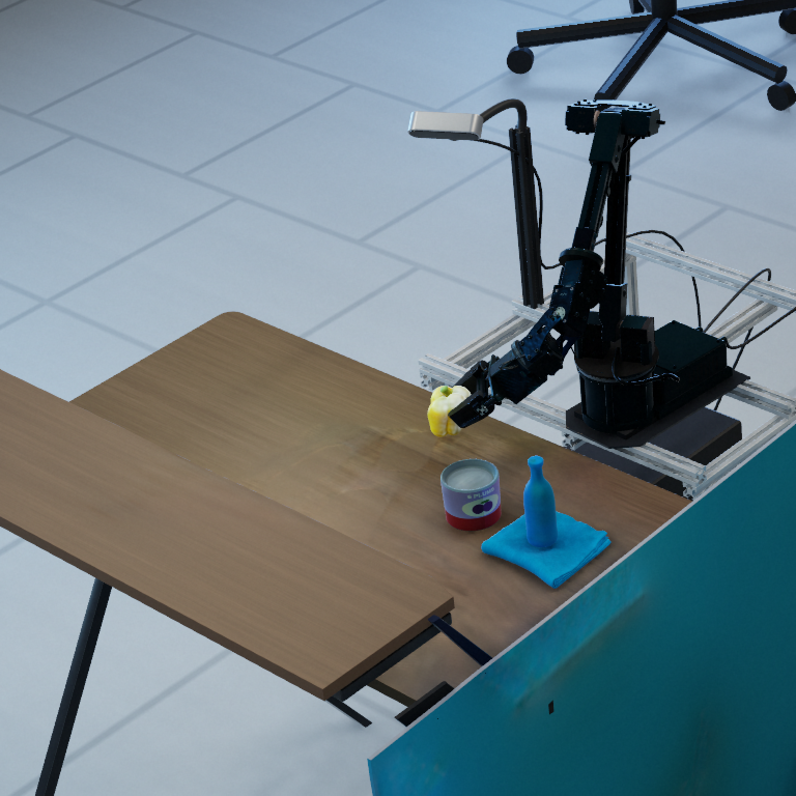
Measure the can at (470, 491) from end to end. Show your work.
True size ≈ 8.4 cm
Edges: (468, 459), (473, 530)
Apparent size = sqrt((473 - 468)^2 + (530 - 459)^2) = 71 px
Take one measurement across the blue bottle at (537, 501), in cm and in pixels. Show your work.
True size ≈ 3.4 cm
Edges: (523, 502), (554, 500)
Apparent size = sqrt((554 - 523)^2 + (502 - 500)^2) = 31 px
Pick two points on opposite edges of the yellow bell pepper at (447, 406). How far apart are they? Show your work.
True size ≈ 6.0 cm
Edges: (440, 437), (453, 386)
Apparent size = sqrt((453 - 440)^2 + (437 - 386)^2) = 53 px
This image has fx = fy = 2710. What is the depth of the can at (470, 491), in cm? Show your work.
Depth = focal length * true size / apparent size = 2710 * 8.4 / 71 = 320.6 cm
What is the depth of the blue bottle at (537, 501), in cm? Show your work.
Depth = focal length * true size / apparent size = 2710 * 3.4 / 31 = 297.2 cm
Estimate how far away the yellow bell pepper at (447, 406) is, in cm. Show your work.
Depth = focal length * true size / apparent size = 2710 * 6.0 / 53 = 306.8 cm
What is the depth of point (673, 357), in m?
3.308
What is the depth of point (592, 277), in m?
3.069
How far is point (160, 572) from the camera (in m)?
2.833
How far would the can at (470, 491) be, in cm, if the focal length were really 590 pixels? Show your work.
Depth = focal length * true size / apparent size = 590 * 8.4 / 71 = 69.8 cm
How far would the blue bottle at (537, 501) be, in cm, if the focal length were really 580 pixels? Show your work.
Depth = focal length * true size / apparent size = 580 * 3.4 / 31 = 63.6 cm
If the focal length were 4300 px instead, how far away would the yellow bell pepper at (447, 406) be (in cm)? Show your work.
Depth = focal length * true size / apparent size = 4300 * 6.0 / 53 = 486.8 cm
